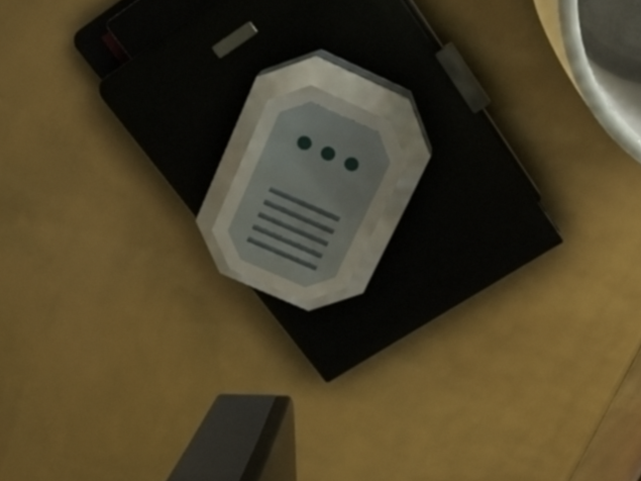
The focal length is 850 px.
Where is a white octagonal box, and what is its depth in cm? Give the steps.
Position in the image: (297, 217)
Edges: (263, 291), (365, 69)
Apparent size = √((365 − 263)² + (291 − 69)²) = 244 px
Physical size ≈ 6.0 cm
Distance from the camera = focal length × physical size ÷ apparent size = 850 × 6.0 ÷ 244 = 20.9 cm
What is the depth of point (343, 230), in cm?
20.4
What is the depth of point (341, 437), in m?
0.26
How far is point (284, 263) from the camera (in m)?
0.21
